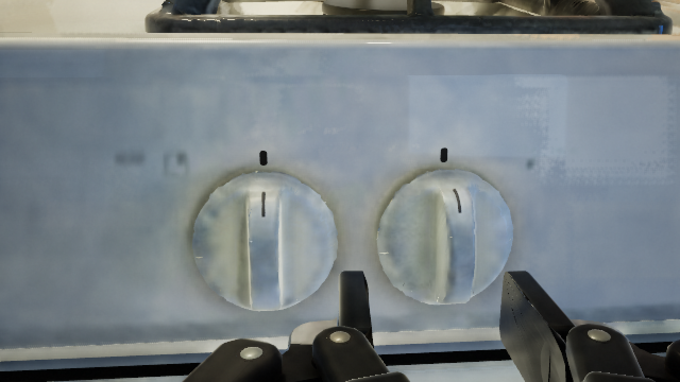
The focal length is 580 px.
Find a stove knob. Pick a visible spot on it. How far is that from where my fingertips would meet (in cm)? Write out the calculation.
Where the fingertips would meet: at (432, 300), depth ≈ 17.1 cm
Stove knob: at (446, 235), depth ≈ 21.7 cm
Forward = object depth - fingertip depth = 21.7 - 17.1 = 4.6 cm
Right of the fingertips ≈ 1.3 cm
Down from the fingertips ≈ -1.6 cm
Distance = sqrt(forward^2 + right^2 + down^2) = sqrt(4.6^2 + 1.3^2 + (-1.6)^2) = 5.0 cm
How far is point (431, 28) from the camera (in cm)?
27.2
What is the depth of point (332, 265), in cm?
23.6
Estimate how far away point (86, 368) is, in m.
0.269
